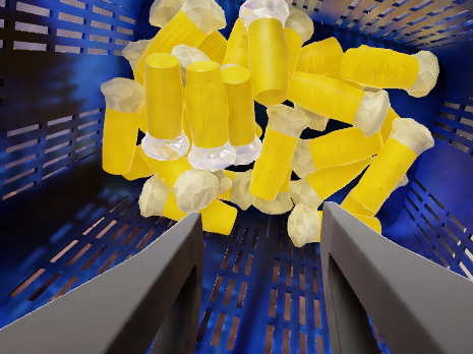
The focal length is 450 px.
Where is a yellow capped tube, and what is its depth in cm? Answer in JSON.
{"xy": [380, 185], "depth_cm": 25.1}
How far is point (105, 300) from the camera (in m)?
0.066
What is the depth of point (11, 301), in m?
0.186
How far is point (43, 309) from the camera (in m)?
0.063
